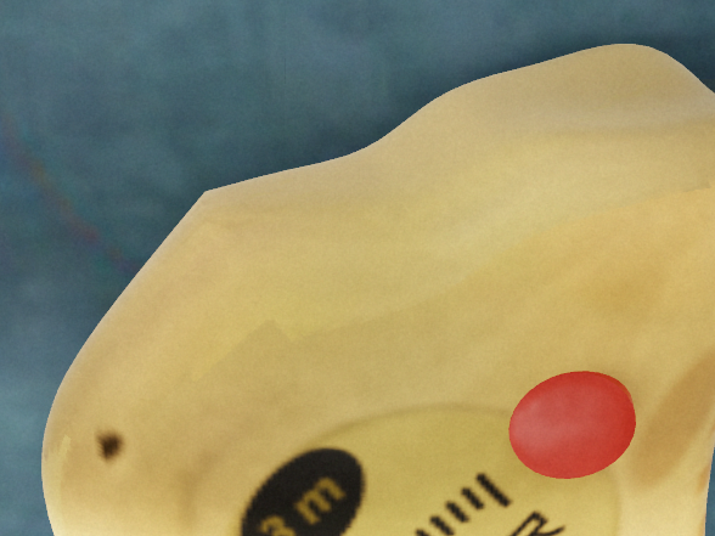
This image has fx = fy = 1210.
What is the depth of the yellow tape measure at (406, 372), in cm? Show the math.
Actual span ≈ 5.7 cm
Opposite edges: (125, 289), (711, 464)
Span in pixels = √((711 - 125)² + (464 - 289)²) = 612 px
Depth = focal length × actual span / span in pixels = 1210 × 5.7 / 612 = 11.3 cm
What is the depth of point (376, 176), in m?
0.114
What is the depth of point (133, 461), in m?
0.108
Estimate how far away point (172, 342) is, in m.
0.106
